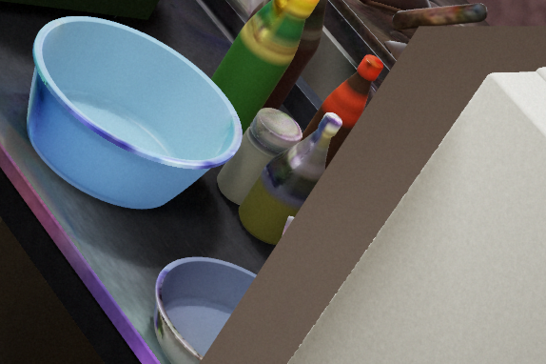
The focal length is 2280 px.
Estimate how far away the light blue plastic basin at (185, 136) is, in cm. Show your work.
Physical span ≈ 24.6 cm
Edge pixels: (33, 72), (220, 165)
Apparent span = √((220 − 33)² + (165 − 72)²) = 209 px
Distance = focal length × physical span / apparent span = 2280 × 24.6 / 209 = 268.4 cm
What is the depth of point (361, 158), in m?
1.44
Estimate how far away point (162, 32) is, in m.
3.12
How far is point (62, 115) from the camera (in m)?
2.67
